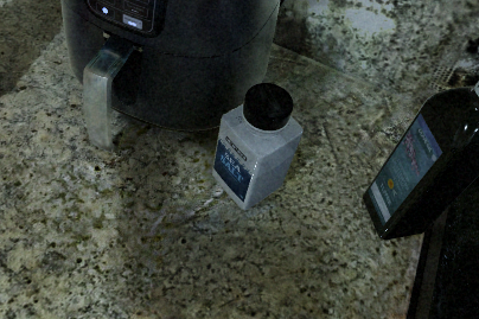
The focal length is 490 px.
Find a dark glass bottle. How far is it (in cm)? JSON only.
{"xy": [477, 126], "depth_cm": 47.5}
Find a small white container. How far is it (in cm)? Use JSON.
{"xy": [244, 152], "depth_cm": 55.4}
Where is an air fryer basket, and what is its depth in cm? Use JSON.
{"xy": [126, 81], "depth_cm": 62.4}
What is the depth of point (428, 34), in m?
0.716
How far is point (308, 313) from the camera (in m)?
0.569
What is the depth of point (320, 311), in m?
0.573
